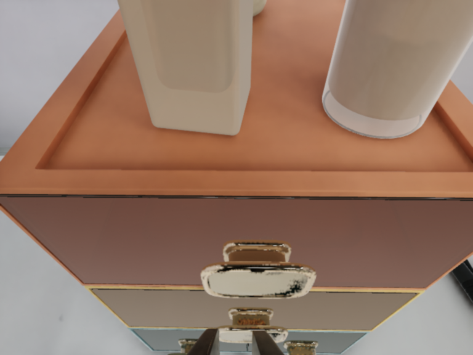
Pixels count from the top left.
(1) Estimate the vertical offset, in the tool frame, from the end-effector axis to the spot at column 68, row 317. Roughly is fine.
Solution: The gripper's vertical error to the spot at column 68, row 317, expressed in its own frame, is 15 centimetres down.
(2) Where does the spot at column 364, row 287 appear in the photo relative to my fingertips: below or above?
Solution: The spot at column 364, row 287 appears above the fingertips in the photo.
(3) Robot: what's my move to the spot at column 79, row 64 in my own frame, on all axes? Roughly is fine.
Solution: Shift 7 centimetres left, 7 centimetres up and 8 centimetres forward.
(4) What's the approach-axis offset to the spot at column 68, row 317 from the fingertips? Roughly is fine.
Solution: 12 centimetres or so.
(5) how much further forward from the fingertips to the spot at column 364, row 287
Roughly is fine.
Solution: Roughly 3 centimetres.
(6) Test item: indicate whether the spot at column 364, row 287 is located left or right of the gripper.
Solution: Right, no doubt.
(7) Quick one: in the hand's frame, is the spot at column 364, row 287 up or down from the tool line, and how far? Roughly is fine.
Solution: The up/down move of the end effector in its own frame that lines it up with the spot at column 364, row 287 is 2 centimetres down.
